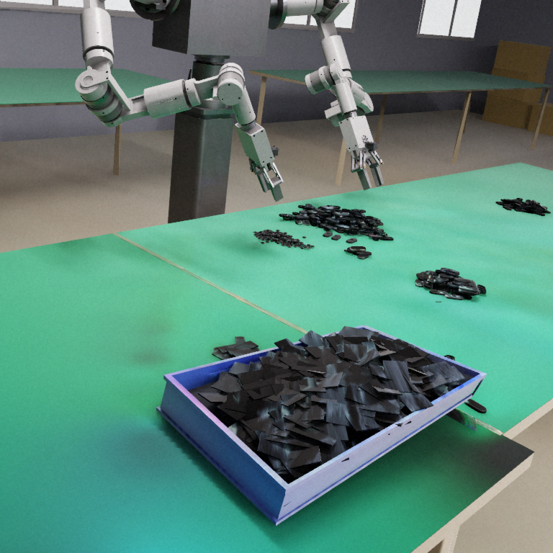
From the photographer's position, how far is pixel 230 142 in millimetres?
2372

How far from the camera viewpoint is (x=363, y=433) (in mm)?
1110

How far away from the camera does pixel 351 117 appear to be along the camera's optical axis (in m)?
2.151

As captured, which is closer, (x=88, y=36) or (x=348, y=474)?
(x=348, y=474)

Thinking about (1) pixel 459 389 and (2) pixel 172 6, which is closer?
(1) pixel 459 389

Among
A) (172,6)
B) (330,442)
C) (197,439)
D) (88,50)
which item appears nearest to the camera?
(330,442)

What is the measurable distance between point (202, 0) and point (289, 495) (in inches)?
61.74

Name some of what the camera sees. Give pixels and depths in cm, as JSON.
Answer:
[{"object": "blue crate", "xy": [245, 464], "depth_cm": 101.6}]

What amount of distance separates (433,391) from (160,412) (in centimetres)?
43.6

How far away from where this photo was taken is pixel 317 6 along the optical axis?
7.929ft

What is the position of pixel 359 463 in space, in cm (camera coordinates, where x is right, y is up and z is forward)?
(12.0, -27.0, 107.6)

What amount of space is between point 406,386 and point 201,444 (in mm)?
334

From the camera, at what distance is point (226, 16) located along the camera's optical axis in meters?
2.176

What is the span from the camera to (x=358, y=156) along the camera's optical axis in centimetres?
215.7

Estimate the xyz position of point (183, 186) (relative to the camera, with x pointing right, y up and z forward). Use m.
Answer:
(-0.298, 0.286, 2.376)

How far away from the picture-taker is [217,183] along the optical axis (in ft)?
7.843

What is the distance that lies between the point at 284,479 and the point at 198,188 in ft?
4.824

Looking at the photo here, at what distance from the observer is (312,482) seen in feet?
3.260
